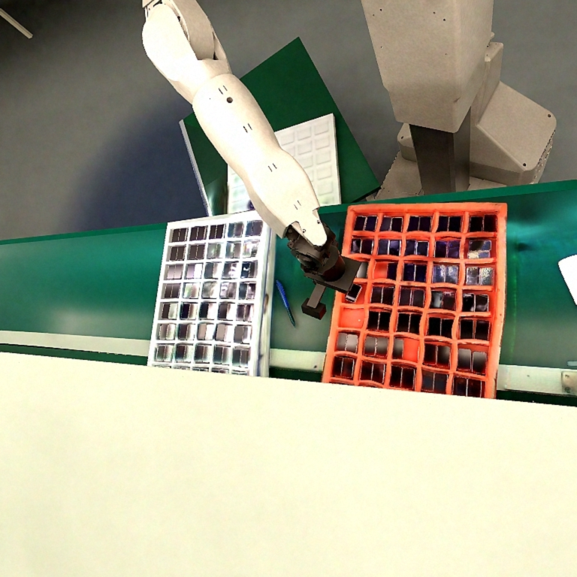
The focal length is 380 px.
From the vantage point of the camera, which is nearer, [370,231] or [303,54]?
[370,231]

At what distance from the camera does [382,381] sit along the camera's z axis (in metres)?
0.831

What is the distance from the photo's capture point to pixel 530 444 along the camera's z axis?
25.0 cm

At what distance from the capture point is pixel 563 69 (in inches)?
63.79

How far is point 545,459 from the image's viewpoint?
0.245 metres

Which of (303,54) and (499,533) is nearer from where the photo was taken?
(499,533)

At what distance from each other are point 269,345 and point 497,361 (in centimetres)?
51.3

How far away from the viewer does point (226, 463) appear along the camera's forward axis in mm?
333

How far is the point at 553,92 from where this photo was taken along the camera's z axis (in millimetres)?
1615

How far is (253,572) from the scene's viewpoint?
30.1 centimetres

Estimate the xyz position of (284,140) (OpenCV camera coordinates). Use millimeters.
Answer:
(-16, -568, 1470)

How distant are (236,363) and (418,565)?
29.03 inches

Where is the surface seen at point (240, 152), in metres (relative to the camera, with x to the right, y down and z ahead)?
(-0.080, -0.226, 0.636)

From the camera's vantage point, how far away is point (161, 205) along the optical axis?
2.410m

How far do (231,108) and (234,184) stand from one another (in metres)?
0.905

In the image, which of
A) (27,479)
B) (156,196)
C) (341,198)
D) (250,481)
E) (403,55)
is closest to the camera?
(250,481)

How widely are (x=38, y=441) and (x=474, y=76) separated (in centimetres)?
105.7

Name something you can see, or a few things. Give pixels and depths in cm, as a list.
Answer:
- orange tray (344, 321): 91.2 cm
